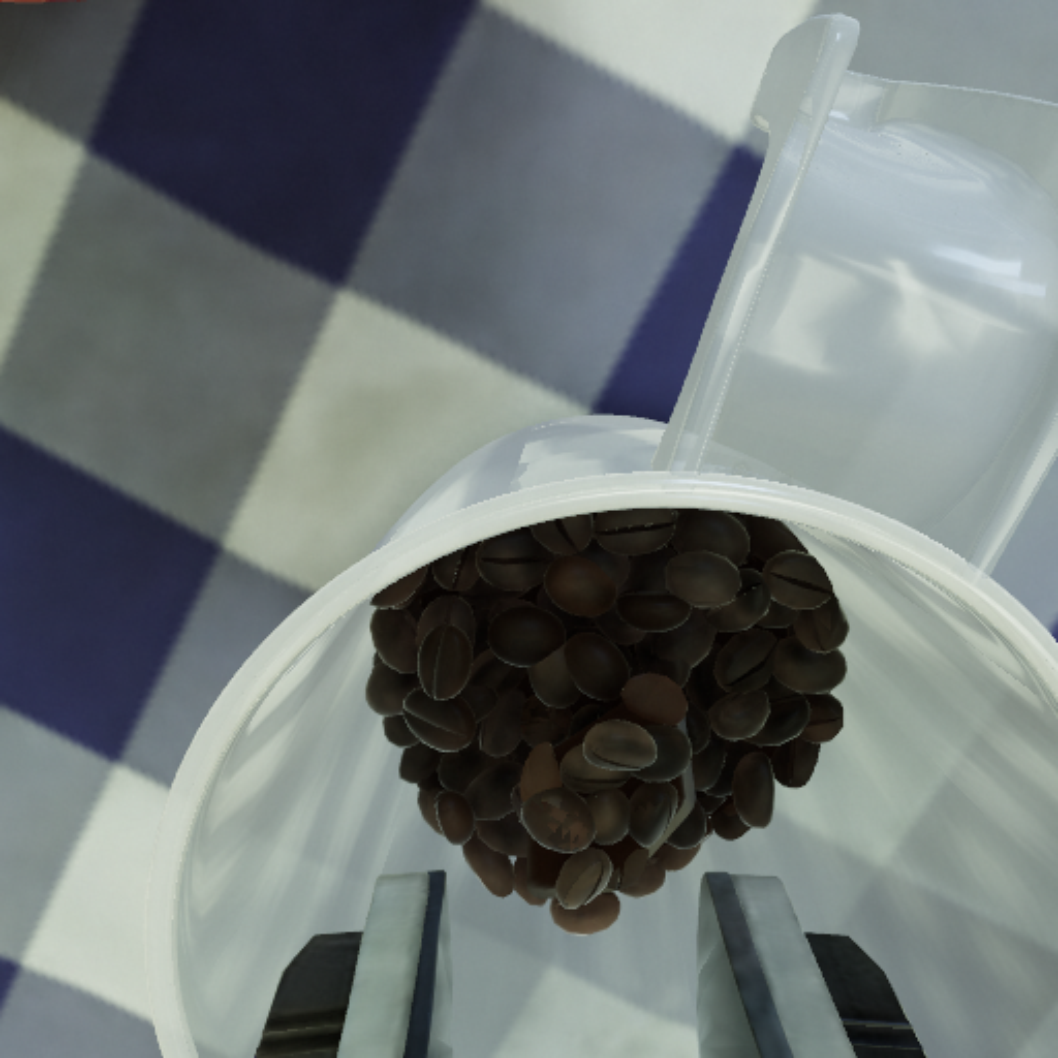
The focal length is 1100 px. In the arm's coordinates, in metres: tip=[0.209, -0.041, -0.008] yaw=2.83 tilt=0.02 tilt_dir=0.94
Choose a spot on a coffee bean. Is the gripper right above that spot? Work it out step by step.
Coffee bean: at (453, 732)
Going straight down, the gripper lands at: (564, 813)
Error right in the image ~ -0.014 m
Error up in the image ~ 0.006 m
Image right, in the arm's axes = (cos(yaw), sin(yaw)) = (cos(2.83), sin(2.83)) = (-0.952, 0.307)
Image up, in the arm's axes = (-sin(yaw), cos(yaw)) = (-0.307, -0.952)
Move = error right * image right + error up * image up = -0.014 * (-0.952, 0.307) + 0.006 * (-0.307, -0.952) = (0.011, -0.010) m
Target = tip + move = (0.209, -0.041) + (0.011, -0.010) = (0.220, -0.051) m
Length of the move = sqrt(0.011**2 + (-0.010)**2) = 0.015 m
Lined up (within 0.02 m)? 0.015 < 0.02, so yes
